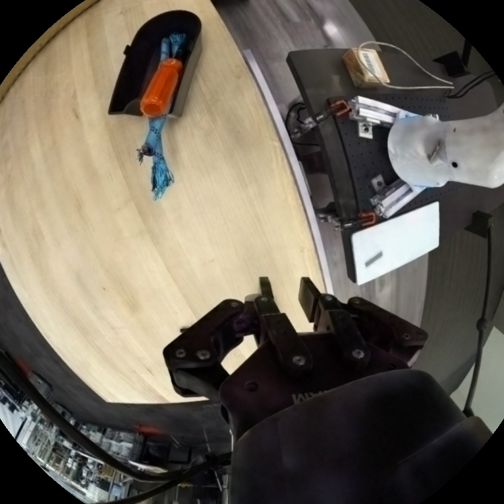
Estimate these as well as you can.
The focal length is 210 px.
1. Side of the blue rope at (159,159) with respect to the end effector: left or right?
Left!
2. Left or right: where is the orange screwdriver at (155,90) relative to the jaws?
The orange screwdriver at (155,90)? left.
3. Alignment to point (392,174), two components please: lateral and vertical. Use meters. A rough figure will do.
Move 0.32 meters to the right and 0.14 meters up to align with point (392,174).
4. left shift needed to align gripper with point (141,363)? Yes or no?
Yes.
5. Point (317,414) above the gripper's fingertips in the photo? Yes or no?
No.
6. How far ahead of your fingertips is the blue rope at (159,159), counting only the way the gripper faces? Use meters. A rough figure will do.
The blue rope at (159,159): 0.07 meters.
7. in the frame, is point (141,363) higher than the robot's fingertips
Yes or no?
No.
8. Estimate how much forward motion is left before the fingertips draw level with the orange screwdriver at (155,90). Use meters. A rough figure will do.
Still 0.03 meters.
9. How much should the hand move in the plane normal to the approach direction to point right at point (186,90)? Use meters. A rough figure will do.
The alignment correction needed for point (186,90) in the gripper's own frame is 0.11 meters to the left and 0.23 meters up.
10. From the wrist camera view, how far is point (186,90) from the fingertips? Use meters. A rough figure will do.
That's about 0.28 meters.
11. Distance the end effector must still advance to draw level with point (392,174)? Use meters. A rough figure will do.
0.27 meters forward.
